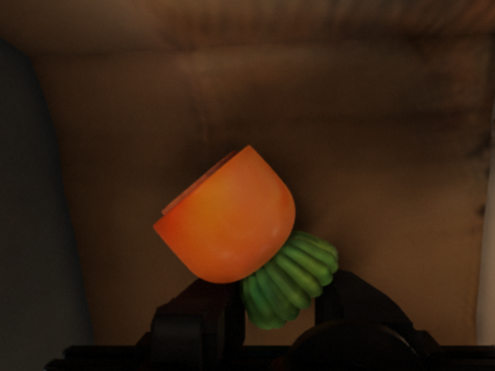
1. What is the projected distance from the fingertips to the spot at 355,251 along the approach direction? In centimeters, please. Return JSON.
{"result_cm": 1}
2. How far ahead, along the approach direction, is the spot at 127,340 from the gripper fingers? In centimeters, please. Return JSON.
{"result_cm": 2}
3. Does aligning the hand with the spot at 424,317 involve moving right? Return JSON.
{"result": true}
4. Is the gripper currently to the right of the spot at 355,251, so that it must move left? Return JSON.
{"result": false}
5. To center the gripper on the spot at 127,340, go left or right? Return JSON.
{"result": "left"}
